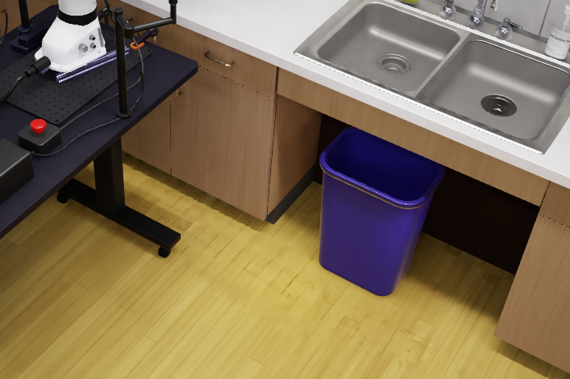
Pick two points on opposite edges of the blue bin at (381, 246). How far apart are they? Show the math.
Actual size: about 36.6 cm
Edge pixels: (321, 194), (420, 232)
Size in pixels = sqrt((420 - 321)^2 + (232 - 194)^2) = 106 px
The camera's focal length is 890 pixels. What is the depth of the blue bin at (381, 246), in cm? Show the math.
Distance = focal length * actual size / size in pixels = 890 * 36.6 / 106 = 307.3 cm
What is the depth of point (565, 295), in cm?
274.0
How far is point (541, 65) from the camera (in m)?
2.88
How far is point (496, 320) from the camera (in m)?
3.17
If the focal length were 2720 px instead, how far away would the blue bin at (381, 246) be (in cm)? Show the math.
Distance = focal length * actual size / size in pixels = 2720 * 36.6 / 106 = 939.2 cm
